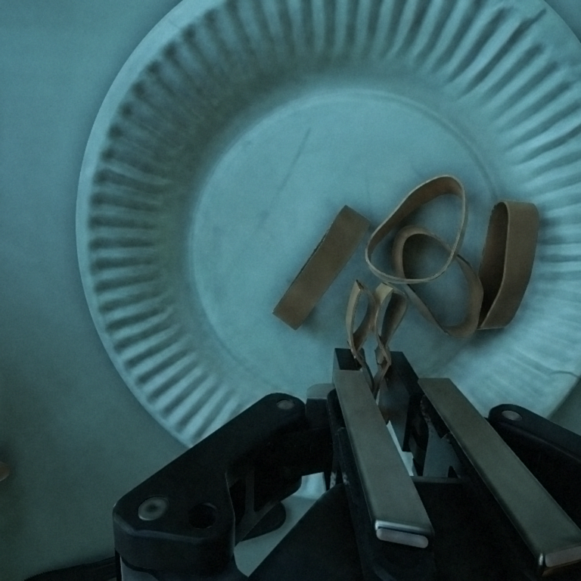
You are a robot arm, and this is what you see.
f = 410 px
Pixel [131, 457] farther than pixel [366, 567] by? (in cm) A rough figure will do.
It's 14 cm deeper.
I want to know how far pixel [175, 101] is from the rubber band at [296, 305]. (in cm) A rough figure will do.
About 9 cm, straight-line.
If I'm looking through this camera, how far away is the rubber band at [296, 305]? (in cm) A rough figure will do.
The rubber band at [296, 305] sits about 17 cm away.
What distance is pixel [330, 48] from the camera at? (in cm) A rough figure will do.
It's 16 cm away.
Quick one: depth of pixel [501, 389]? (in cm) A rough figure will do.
Estimated at 19 cm.
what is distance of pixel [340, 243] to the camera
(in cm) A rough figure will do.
It's roughly 16 cm from the lens.
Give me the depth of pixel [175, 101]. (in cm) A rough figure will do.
I'd estimate 16 cm.
